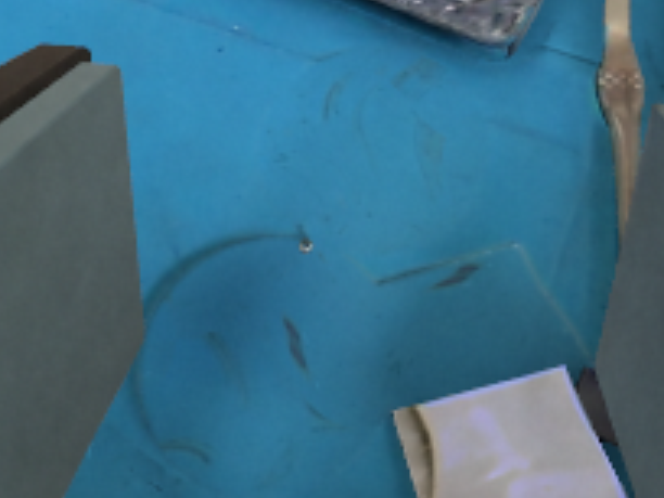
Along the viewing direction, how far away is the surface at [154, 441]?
12.8 cm
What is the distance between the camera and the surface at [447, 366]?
12.8 cm
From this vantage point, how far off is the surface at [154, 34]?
15.2 cm
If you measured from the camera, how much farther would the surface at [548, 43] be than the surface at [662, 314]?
8.7 cm
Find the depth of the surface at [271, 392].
12.9 cm
